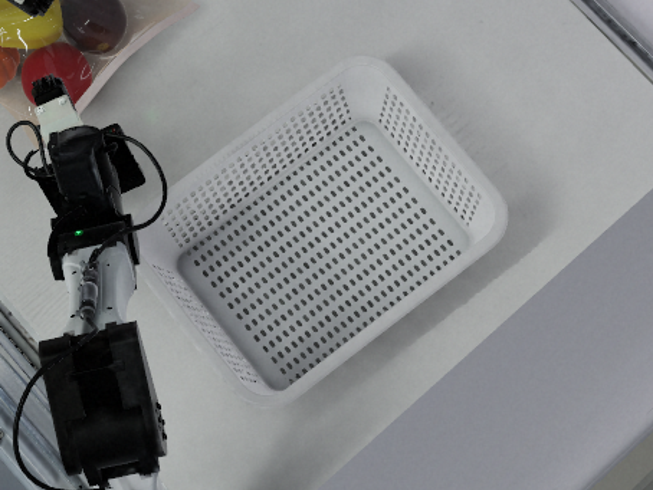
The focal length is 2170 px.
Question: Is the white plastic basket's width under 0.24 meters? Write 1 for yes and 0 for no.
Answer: 0

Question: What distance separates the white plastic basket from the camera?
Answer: 2.4 meters

